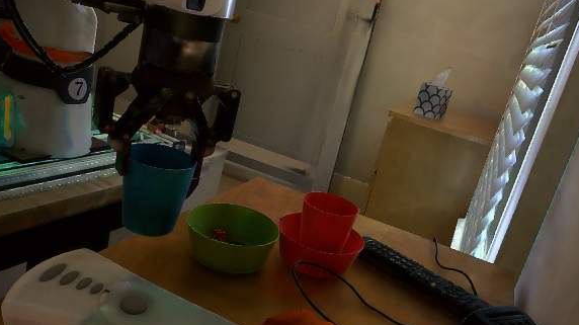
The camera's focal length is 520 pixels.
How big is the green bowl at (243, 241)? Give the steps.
True span ≈ 10.4 cm
Opposite edges: (188, 232), (274, 244)
Span in the image = √((274 - 188)² + (244 - 232)²) = 87 px
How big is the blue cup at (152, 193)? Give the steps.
True span ≈ 10.5 cm
Opposite edges: (141, 235), (166, 145)
Span in the image = √((166 - 141)² + (235 - 145)²) = 93 px
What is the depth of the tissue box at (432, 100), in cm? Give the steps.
True span ≈ 19.9 cm
Opposite edges: (427, 117), (442, 72)
Span in the image = √((442 - 427)² + (117 - 72)²) = 47 px
Distance from the camera = focal length · true span / span in the image = 520 · 19.9 / 47 = 220.2 cm
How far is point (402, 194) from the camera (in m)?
2.164
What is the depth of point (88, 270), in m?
0.291
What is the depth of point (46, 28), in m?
0.742
